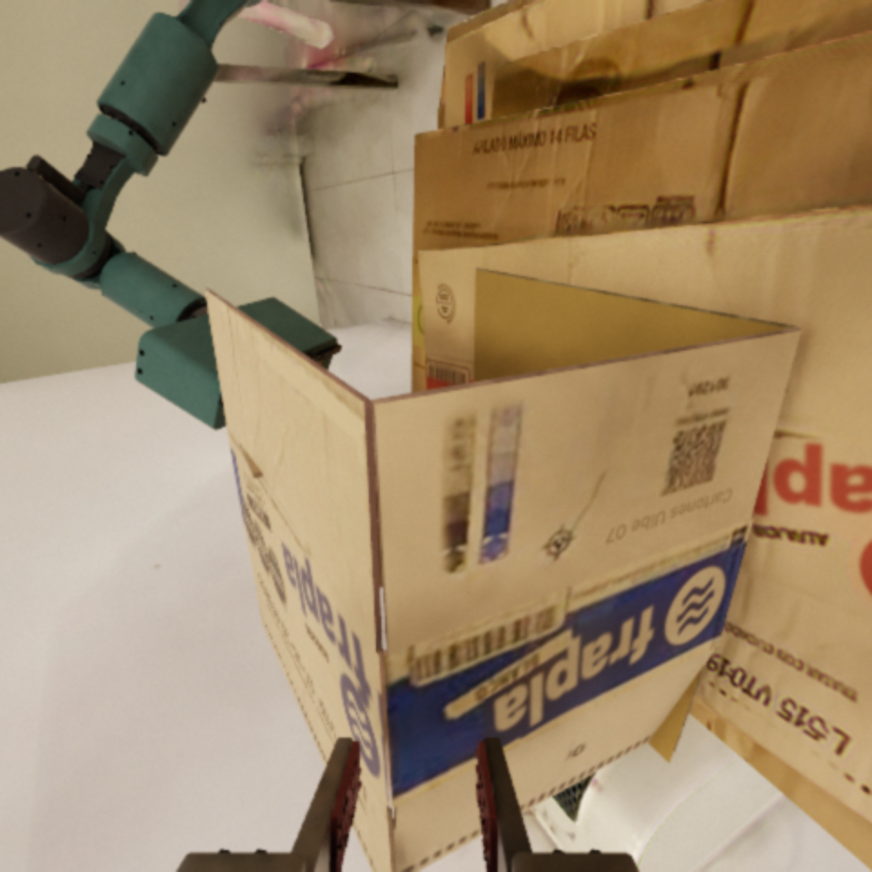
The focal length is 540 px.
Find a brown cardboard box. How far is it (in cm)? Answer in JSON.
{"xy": [567, 629], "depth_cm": 22.5}
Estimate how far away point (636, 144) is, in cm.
31.7
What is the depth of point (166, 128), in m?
0.45
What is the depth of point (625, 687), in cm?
26.4
